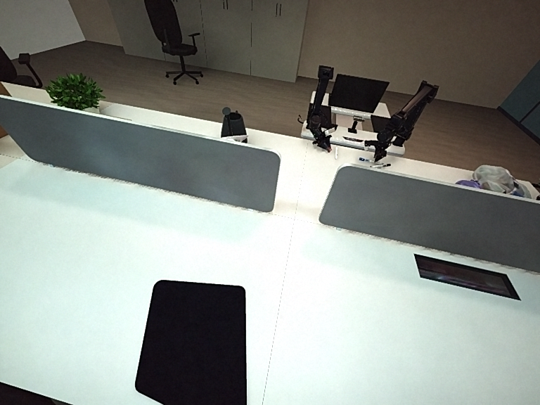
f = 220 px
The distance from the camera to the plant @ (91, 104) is 1.36 metres.
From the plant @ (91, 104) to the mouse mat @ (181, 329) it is 1.49 metres.
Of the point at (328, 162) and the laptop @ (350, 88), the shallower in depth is the point at (328, 162).
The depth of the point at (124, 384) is 0.56 metres.
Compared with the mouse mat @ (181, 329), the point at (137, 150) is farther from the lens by 0.21 metres.
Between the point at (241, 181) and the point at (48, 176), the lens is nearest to the point at (241, 181).
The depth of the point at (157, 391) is 0.55 metres.
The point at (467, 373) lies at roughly 0.64 metres from the camera.
